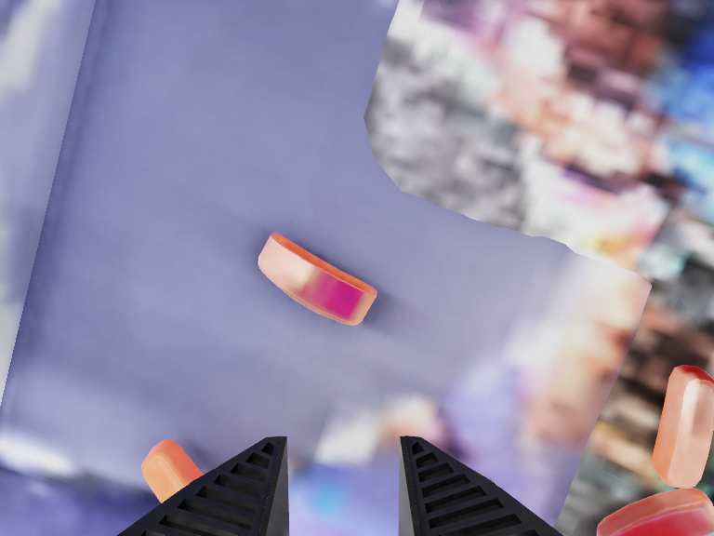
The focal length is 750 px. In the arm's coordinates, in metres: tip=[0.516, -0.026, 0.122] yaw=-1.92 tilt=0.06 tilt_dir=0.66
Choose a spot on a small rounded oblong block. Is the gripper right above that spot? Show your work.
Small rounded oblong block: at (688, 438)
Where the gripper would land: (359, 377)
Error right in the picture ≈ 0.090 m
Error up in the picture ≈ -0.009 m
Picture right, in the arm's axes = (cos(yaw), sin(yaw)) = (cos(-1.92), sin(-1.92)) = (-0.342, -0.940)
Picture up, in the arm's axes = (-sin(yaw), cos(yaw)) = (0.940, -0.342)
Move = error right * picture right + error up * picture up = 0.090 * (-0.342, -0.940) + (-0.009) * (0.940, -0.342) = (-0.039, -0.082) m
Target = tip + move = (0.516, -0.026) + (-0.039, -0.082) = (0.477, -0.108) m
Length of the move = sqrt((-0.039)^2 + (-0.082)^2) = 0.091 m
Lined up (within 0.02 m)? 0.091 >= 0.02, so no
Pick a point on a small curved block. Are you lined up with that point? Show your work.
Small curved block: at (323, 286)
Where the gripper would land: (359, 377)
Error right in the picture ≈ -0.009 m
Error up in the picture ≈ 0.033 m
Picture right, in the arm's axes = (cos(yaw), sin(yaw)) = (cos(-1.92), sin(-1.92)) = (-0.342, -0.940)
Picture up, in the arm's axes = (-sin(yaw), cos(yaw)) = (0.940, -0.342)
Move = error right * picture right + error up * picture up = -0.009 * (-0.342, -0.940) + 0.033 * (0.940, -0.342) = (0.034, -0.003) m
Target = tip + move = (0.516, -0.026) + (0.034, -0.003) = (0.550, -0.029) m
Length of the move = sqrt(0.034^2 + (-0.003)^2) = 0.034 m
Lined up (within 0.02 m)? 0.034 >= 0.02, so no
